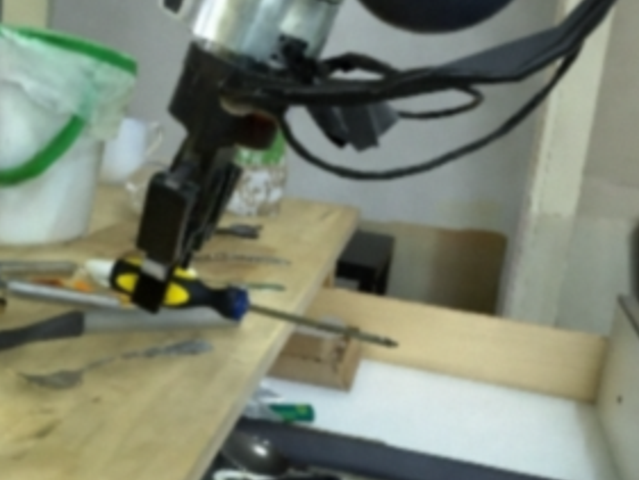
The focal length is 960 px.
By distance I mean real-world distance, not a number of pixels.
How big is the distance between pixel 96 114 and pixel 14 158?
0.10 m

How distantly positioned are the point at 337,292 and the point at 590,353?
34.0 centimetres

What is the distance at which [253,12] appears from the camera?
0.56 metres

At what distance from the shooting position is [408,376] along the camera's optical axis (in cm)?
136.7

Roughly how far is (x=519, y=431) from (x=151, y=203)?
78.9 centimetres

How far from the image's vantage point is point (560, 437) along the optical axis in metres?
1.24

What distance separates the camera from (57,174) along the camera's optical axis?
3.283ft

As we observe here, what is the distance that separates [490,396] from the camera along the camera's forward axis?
1.34 m

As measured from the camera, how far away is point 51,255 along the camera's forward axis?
990mm

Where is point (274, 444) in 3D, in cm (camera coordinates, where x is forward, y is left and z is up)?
(100.7, 5.0, -21.2)

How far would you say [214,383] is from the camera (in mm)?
707

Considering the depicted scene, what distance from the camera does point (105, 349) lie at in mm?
742

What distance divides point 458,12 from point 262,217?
34.24 inches

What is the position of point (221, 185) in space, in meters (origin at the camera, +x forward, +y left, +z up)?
(0.637, 0.066, 0.036)
